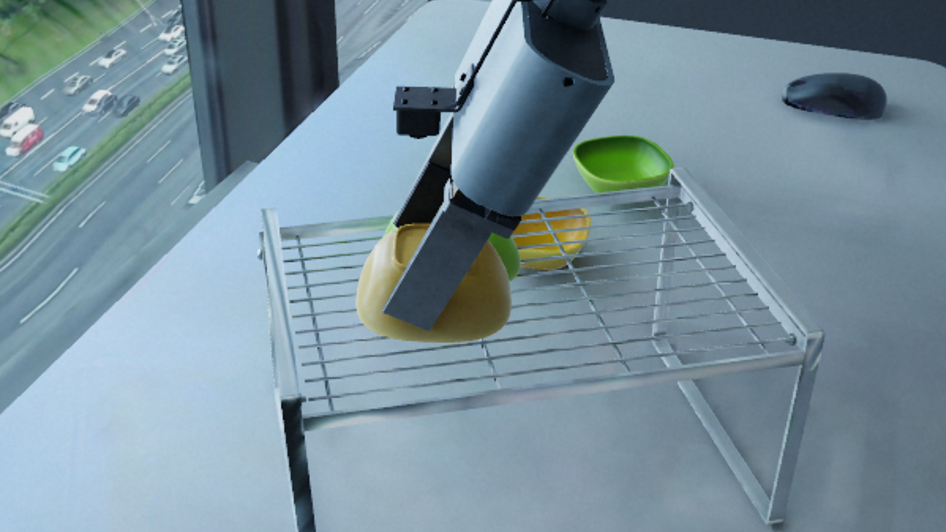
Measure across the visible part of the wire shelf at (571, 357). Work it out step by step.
Actual span ≈ 33.5 cm
Endpoints: (276, 402), (816, 321)
Span in pixels = √((816 − 276)² + (402 − 321)²) = 546 px
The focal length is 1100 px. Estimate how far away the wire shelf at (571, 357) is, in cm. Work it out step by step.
Depth = focal length × actual span ÷ span in pixels = 1100 × 33.5 ÷ 546 = 67.5 cm
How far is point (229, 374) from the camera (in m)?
0.914
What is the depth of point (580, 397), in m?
0.880
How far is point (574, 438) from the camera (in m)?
0.841
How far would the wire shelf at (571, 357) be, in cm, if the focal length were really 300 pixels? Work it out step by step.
Depth = focal length × actual span ÷ span in pixels = 300 × 33.5 ÷ 546 = 18.4 cm
